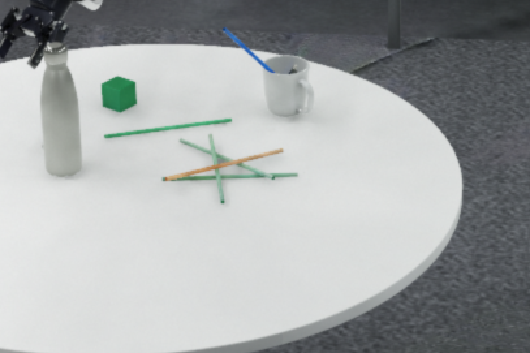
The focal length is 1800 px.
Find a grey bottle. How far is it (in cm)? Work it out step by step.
Position in the image: (54, 132)
Edge pixels: (41, 120), (79, 117)
Size in pixels = sqrt((79 - 41)^2 + (120 - 117)^2) = 38 px
Real size ≈ 6.8 cm
Depth = focal length * real size / size in pixels = 1800 * 6.8 / 38 = 322.1 cm
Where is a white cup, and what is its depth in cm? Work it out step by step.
Position in the image: (292, 95)
Edge pixels: (283, 55), (291, 117)
Size in pixels = sqrt((291 - 283)^2 + (117 - 55)^2) = 63 px
Real size ≈ 12.6 cm
Depth = focal length * real size / size in pixels = 1800 * 12.6 / 63 = 360.0 cm
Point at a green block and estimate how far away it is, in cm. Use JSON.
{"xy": [115, 97], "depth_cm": 354.0}
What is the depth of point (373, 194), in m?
3.210
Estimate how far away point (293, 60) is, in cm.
352.2
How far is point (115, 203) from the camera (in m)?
3.217
